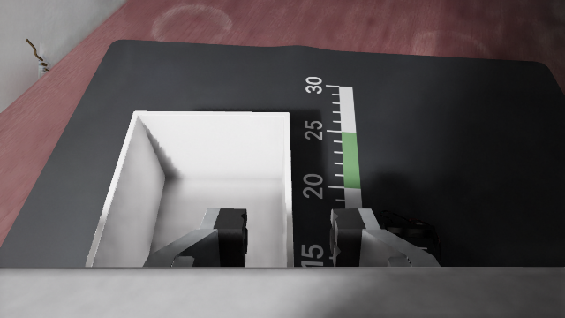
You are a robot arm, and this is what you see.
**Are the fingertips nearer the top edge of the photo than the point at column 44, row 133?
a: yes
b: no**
b: no

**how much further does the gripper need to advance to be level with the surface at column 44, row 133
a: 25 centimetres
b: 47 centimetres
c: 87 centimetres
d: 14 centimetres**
d: 14 centimetres

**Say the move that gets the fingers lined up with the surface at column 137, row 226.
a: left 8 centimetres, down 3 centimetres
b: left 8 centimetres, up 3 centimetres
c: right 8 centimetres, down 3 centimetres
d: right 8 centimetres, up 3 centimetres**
a: left 8 centimetres, down 3 centimetres

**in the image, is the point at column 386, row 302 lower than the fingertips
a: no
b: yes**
b: yes

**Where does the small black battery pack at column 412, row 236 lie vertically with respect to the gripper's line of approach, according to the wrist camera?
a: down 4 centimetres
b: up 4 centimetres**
a: down 4 centimetres

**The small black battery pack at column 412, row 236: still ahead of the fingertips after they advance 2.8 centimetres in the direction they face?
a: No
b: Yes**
b: Yes

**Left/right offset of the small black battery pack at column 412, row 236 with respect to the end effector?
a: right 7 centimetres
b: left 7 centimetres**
a: right 7 centimetres

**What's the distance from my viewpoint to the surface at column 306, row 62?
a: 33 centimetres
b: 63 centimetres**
a: 33 centimetres

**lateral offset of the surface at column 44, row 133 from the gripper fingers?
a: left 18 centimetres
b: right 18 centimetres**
a: left 18 centimetres

